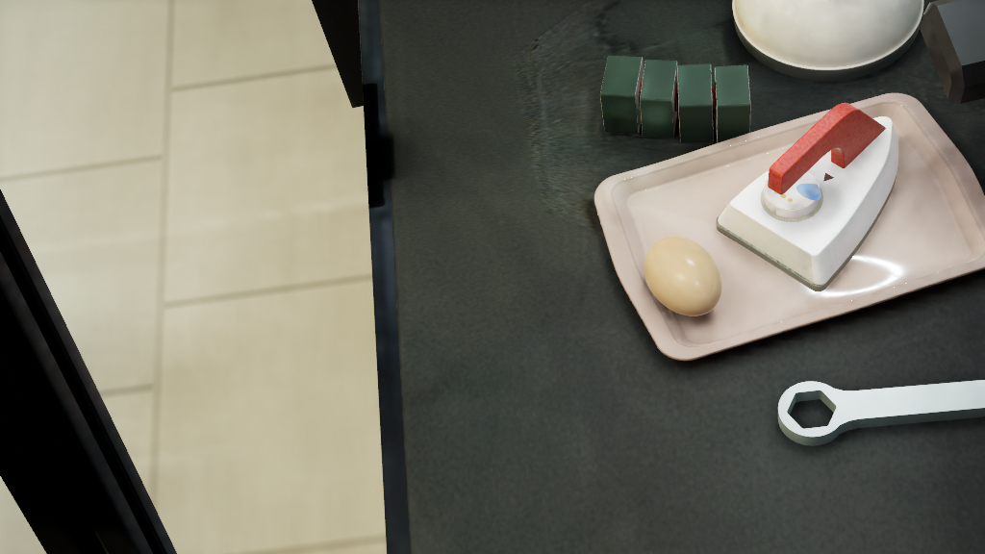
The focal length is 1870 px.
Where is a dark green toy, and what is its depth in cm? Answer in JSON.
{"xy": [694, 95], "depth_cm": 117.6}
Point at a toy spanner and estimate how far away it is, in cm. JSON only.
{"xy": [848, 412], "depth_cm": 105.1}
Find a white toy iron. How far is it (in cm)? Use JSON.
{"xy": [823, 194], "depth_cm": 112.3}
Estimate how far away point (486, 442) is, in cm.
107.9
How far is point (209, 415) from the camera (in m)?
2.051
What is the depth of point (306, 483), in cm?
198.2
